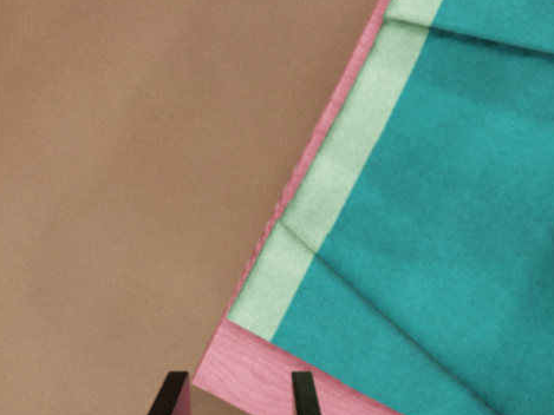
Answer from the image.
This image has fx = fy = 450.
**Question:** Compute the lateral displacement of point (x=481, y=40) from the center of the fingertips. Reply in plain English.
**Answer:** About 0.135m to the right.

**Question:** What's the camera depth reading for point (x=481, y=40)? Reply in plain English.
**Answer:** 0.264m, roughly.

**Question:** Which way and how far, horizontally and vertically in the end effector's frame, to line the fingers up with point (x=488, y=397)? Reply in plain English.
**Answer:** It's 0.130m to the right and 0.048m down.

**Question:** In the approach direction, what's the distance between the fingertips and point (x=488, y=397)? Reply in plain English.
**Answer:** Looks like 0.101m.

